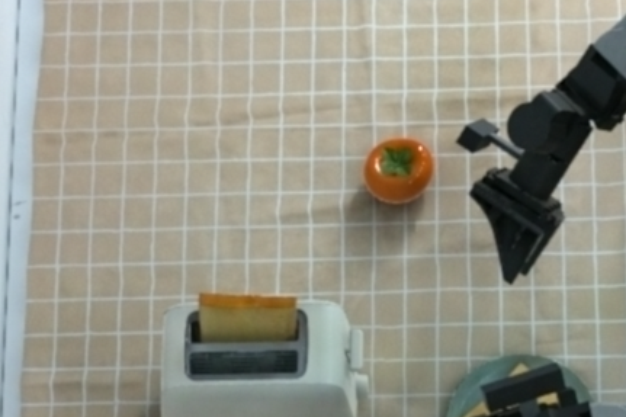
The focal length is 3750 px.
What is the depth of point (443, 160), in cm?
469.5
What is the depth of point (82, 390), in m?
4.549
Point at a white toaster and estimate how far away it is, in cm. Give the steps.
Pixel: (294, 406)
Edges: (161, 375), (360, 370)
Size in the image = sqrt((360 - 161)^2 + (375 - 370)^2) = 199 px
Actual size ≈ 23.2 cm
Distance from the camera = focal length * actual size / size in the image = 3750 * 23.2 / 199 = 437.2 cm
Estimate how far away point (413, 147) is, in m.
4.638
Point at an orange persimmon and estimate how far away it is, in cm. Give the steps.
Pixel: (411, 175)
Edges: (363, 170), (433, 170)
Size in the image = 433 - 363 = 70 px
Actual size ≈ 8.7 cm
Distance from the camera = focal length * actual size / size in the image = 3750 * 8.7 / 70 = 466.1 cm
